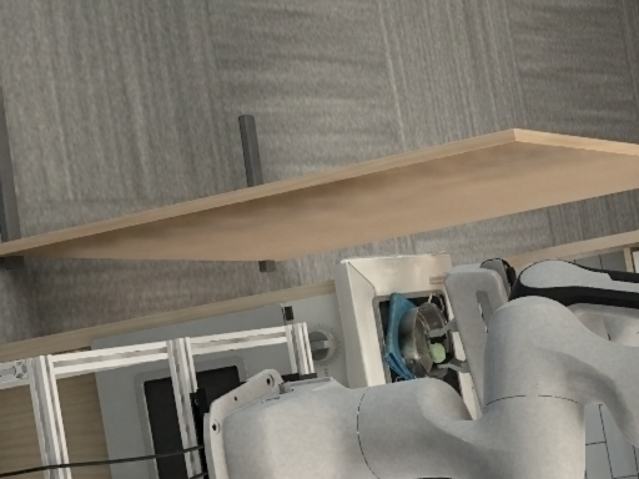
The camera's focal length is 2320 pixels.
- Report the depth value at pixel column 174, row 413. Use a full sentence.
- From the lens, pixel column 174, row 413 is about 3.10 metres away.
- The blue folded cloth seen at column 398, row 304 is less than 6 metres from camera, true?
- yep
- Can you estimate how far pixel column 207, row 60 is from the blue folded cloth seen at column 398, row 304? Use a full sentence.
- In the real scene, the blue folded cloth seen at column 398, row 304 and pixel column 207, row 60 are separated by 1.12 metres, point to point.
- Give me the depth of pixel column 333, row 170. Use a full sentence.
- From the lens, pixel column 333, row 170 is about 3.12 metres away.
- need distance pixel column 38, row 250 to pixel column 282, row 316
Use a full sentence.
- From pixel column 38, row 250 to pixel column 282, row 316 it is 0.56 metres.
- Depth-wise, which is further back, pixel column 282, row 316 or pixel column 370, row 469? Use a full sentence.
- Of pixel column 282, row 316 and pixel column 370, row 469, the one with the larger depth is pixel column 282, row 316.
